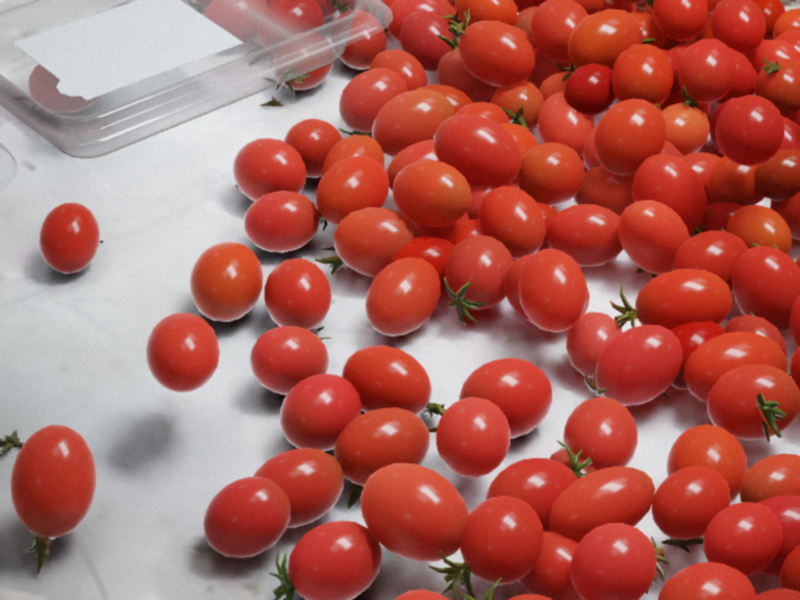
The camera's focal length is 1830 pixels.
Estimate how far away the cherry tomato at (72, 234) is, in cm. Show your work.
Physical size ~ 2.5 cm
Opposite edges: (46, 261), (92, 214)
Size in the image = sqrt((92 - 46)**2 + (261 - 214)**2) = 66 px
Distance from the camera = focal length * physical size / size in the image = 1830 * 2.5 / 66 = 69.3 cm
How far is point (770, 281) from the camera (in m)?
0.642
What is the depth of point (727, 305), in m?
0.633
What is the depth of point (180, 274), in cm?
69.1
